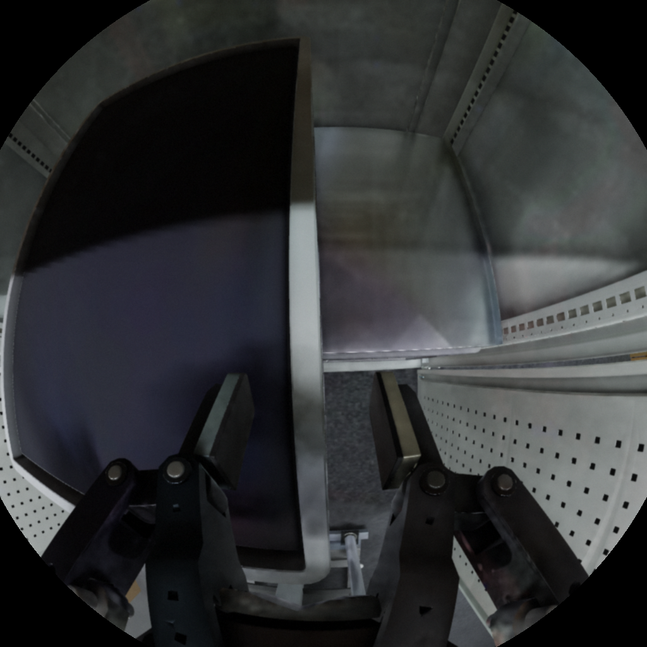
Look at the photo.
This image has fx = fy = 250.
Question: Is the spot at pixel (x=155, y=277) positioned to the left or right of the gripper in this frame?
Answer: left

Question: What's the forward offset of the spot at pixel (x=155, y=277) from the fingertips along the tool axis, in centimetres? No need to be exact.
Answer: roughly 7 cm

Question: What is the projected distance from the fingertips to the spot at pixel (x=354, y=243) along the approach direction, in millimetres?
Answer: roughly 421 mm

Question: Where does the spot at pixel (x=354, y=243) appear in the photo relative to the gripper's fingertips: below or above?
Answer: above

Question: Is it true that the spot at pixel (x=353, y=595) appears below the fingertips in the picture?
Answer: yes

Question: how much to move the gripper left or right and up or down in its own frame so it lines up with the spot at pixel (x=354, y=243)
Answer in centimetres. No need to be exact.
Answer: right by 6 cm; down by 3 cm

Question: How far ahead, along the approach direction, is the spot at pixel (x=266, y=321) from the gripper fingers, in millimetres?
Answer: roughly 51 mm

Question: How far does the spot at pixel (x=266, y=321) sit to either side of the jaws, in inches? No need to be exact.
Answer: left by 1 in

